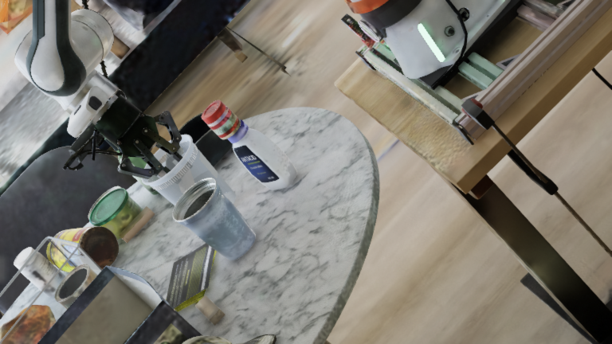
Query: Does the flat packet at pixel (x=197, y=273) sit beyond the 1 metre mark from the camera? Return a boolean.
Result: true
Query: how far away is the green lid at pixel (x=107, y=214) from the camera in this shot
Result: about 3.17 metres
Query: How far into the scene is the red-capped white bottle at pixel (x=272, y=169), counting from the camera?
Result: about 2.87 metres
